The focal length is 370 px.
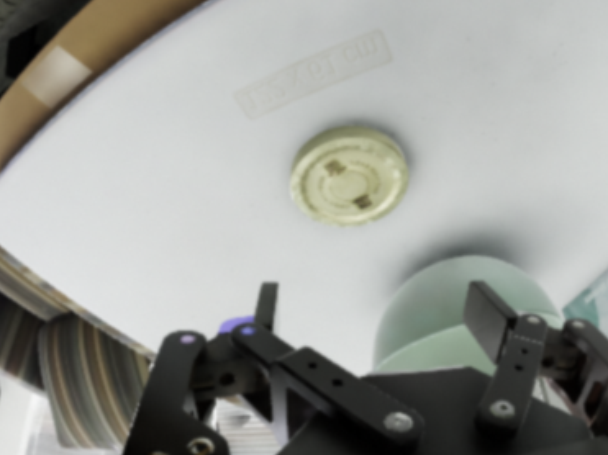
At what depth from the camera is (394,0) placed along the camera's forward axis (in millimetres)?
135

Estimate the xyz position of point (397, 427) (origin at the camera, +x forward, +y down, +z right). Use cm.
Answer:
(6.6, 4.1, 1.9)

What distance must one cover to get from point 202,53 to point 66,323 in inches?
34.69

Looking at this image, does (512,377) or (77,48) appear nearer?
(512,377)

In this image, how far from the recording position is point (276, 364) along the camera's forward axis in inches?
3.52

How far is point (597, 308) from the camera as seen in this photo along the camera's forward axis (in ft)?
0.950

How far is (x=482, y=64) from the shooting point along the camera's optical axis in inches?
6.07

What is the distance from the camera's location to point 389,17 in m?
0.140

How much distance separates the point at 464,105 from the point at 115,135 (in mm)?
187

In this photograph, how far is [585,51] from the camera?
0.140 metres

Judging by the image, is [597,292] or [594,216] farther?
[597,292]

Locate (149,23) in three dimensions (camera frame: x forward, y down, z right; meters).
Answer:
(0.173, -0.115, -0.086)

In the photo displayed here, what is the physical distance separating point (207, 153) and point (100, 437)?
2.836 feet

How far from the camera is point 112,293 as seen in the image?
297mm

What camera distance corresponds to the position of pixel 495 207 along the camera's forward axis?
0.740ft

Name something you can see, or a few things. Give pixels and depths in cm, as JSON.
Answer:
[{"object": "gold jar lid", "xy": [320, 174], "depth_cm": 19.3}]

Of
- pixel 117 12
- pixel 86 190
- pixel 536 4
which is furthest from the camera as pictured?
pixel 86 190

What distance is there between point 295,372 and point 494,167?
18.0 cm
